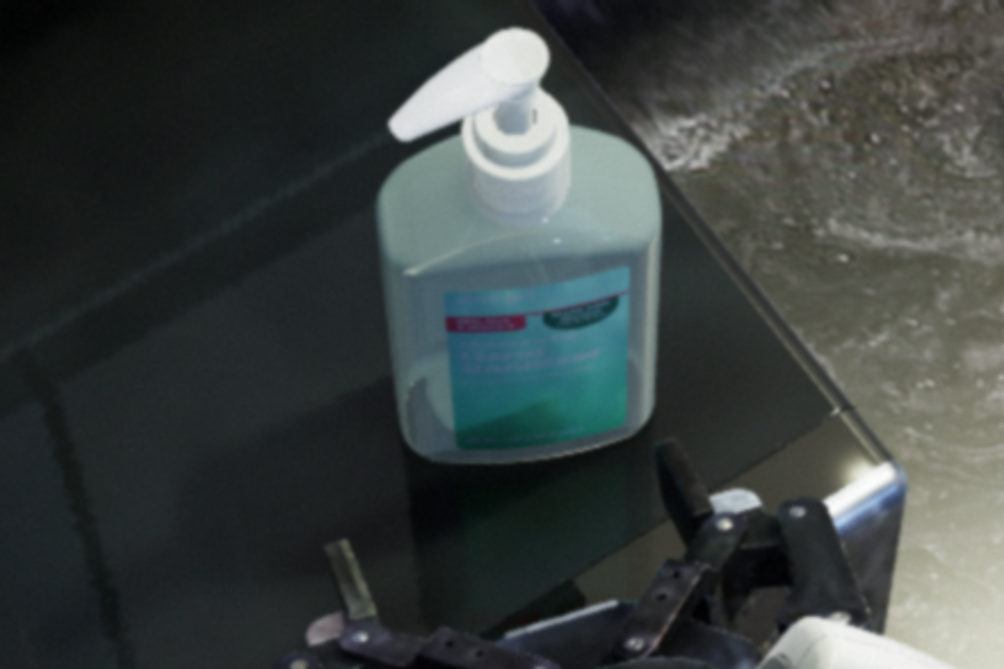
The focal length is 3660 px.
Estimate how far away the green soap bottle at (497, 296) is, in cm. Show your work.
True size ≈ 7.4 cm
Opposite edges: (386, 308), (659, 281)
Size in the image = √((659 - 386)² + (308 - 281)²) = 274 px
Depth = focal length · true size / size in the image = 3660 · 7.4 / 274 = 98.8 cm
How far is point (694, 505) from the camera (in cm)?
96.4
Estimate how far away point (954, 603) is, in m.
1.433
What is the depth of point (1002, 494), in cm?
145.5
